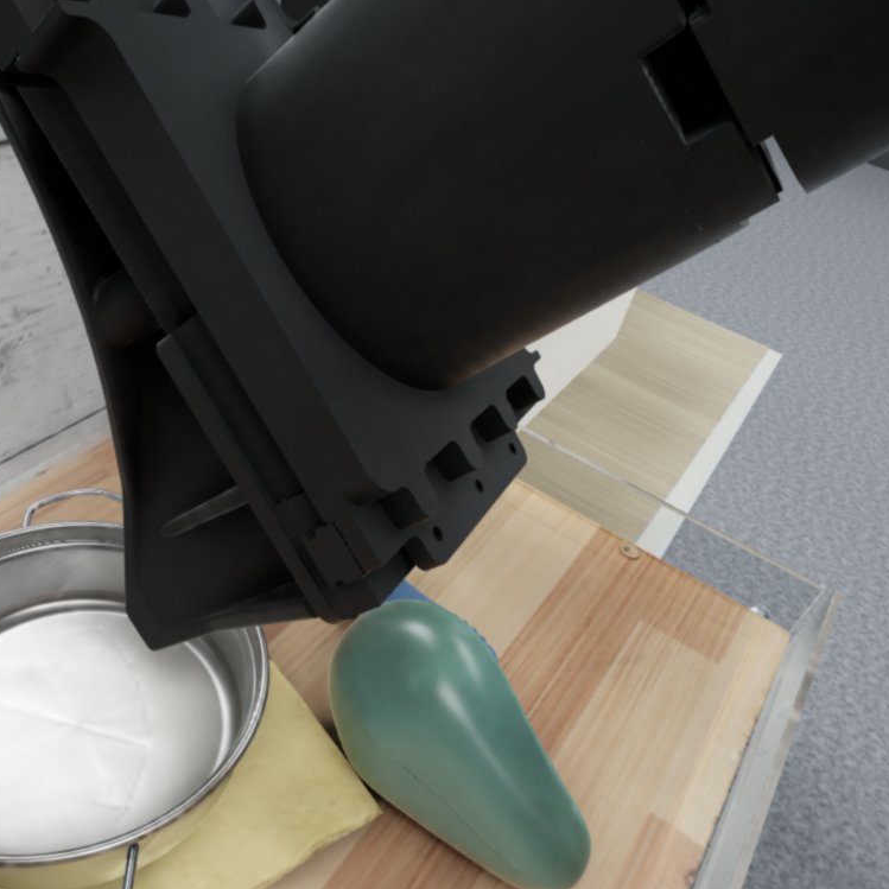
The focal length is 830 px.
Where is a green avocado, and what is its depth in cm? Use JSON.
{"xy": [414, 738], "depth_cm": 20.4}
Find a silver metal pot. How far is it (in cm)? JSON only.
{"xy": [55, 792], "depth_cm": 21.1}
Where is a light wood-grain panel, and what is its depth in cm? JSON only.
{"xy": [725, 431], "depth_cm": 61.2}
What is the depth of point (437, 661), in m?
0.21
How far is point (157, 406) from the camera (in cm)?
16.1
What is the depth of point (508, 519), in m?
0.33
